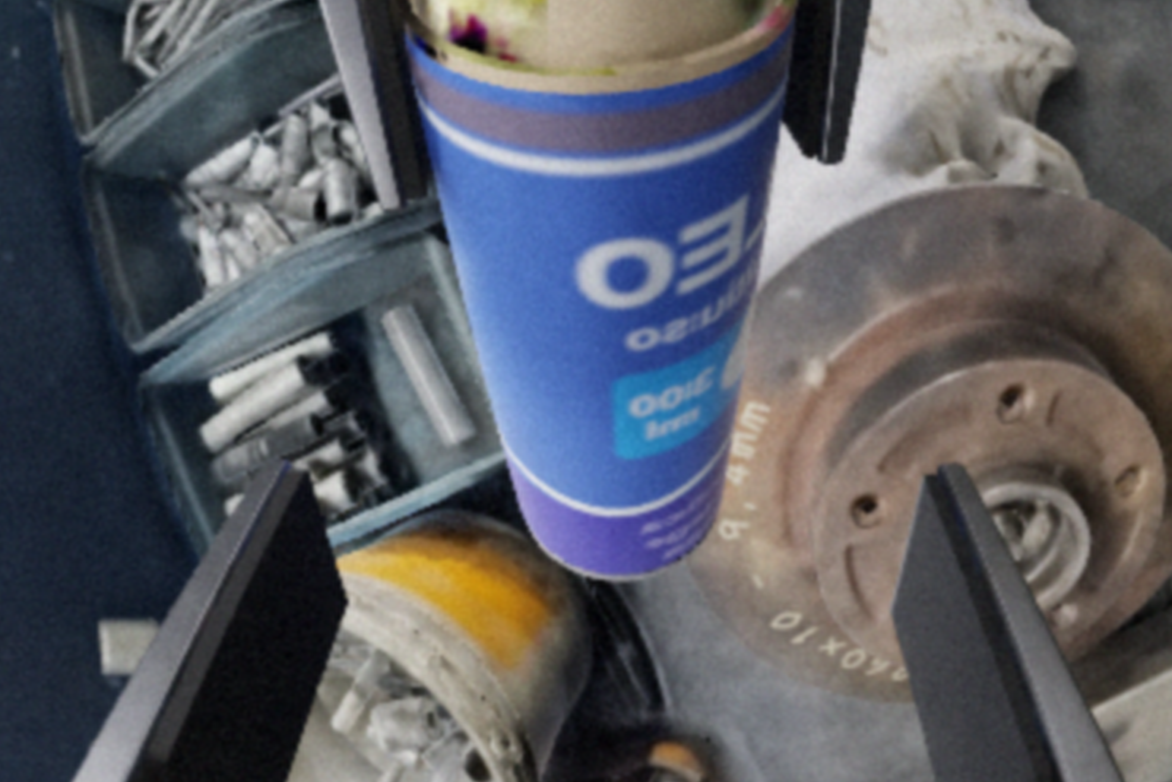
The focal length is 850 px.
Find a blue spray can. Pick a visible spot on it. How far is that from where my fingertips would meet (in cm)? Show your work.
Where the fingertips would meet: pixel (610, 549), depth ≈ 12.1 cm
Blue spray can: pixel (606, 159), depth ≈ 10.3 cm
Ahead = object depth − fingertip depth = 10.3 − 12.1 = -1.8 cm
Right of the fingertips ≈ 0.1 cm
Down from the fingertips ≈ -5.3 cm
Straight-line distance = √(ahead² + right² + down²) = √((-1.8)² + 0.1² + (-5.3)²) = 5.6 cm
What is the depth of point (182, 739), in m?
0.07
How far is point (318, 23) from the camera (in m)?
0.40
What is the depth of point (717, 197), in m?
0.12
